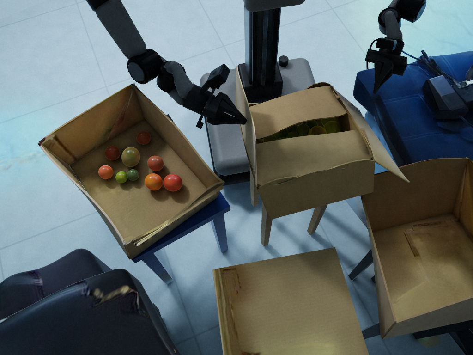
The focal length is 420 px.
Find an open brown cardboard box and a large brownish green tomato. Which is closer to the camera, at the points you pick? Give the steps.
Open brown cardboard box: at (318, 182), depth: about 95.7 cm
Large brownish green tomato: at (131, 159), depth: about 118.6 cm
Compare the depths: 95.7 < 118.6
Answer: open brown cardboard box
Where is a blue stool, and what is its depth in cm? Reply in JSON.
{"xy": [206, 213], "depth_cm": 116.5}
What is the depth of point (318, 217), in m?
1.448
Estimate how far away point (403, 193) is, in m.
1.104
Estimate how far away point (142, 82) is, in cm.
93.9
